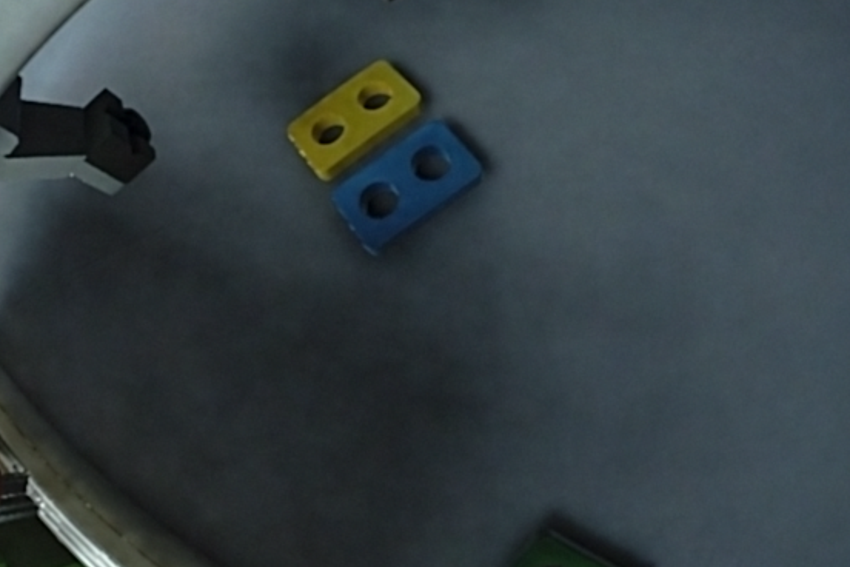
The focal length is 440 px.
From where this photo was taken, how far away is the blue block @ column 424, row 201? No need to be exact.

13 centimeters

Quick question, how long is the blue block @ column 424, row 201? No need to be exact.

4 centimeters

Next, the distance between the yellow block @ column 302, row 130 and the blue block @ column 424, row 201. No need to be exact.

5 centimeters

